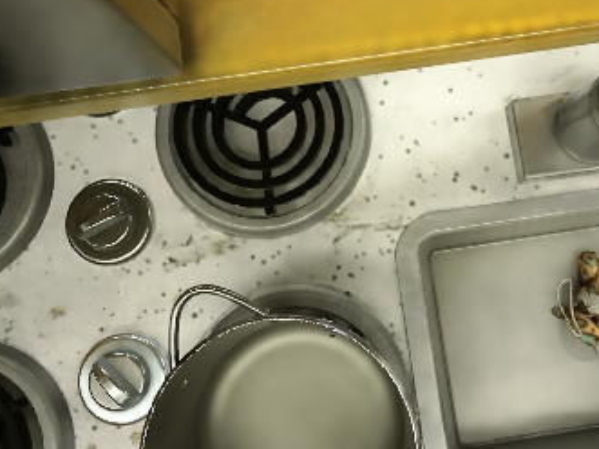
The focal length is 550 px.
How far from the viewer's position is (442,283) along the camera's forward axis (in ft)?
1.306

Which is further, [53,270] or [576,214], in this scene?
[53,270]

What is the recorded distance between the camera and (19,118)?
4.66 inches

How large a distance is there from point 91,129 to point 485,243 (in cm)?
27.8

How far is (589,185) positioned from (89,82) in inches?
12.15

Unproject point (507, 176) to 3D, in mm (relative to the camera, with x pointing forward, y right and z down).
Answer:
(331, 131, -30)

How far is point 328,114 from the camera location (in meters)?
0.347

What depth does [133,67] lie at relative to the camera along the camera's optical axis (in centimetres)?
9.8

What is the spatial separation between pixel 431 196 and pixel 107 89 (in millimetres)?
257

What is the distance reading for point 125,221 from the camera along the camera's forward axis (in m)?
0.357

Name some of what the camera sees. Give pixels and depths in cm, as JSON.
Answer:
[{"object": "plush toy", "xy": [583, 312], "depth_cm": 35.0}, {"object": "stove knob", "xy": [125, 382], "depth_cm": 34.7}]

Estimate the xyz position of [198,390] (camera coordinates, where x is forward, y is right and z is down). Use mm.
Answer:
(320, -53, 89)

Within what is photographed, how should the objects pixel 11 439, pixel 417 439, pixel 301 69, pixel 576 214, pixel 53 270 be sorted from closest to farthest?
pixel 301 69 < pixel 417 439 < pixel 576 214 < pixel 11 439 < pixel 53 270

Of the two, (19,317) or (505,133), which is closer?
(505,133)

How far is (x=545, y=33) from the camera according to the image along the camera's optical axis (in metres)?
0.097

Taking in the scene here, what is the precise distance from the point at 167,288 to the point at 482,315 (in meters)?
0.216

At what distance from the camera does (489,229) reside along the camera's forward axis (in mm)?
340

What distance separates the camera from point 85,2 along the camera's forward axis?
7.5 cm
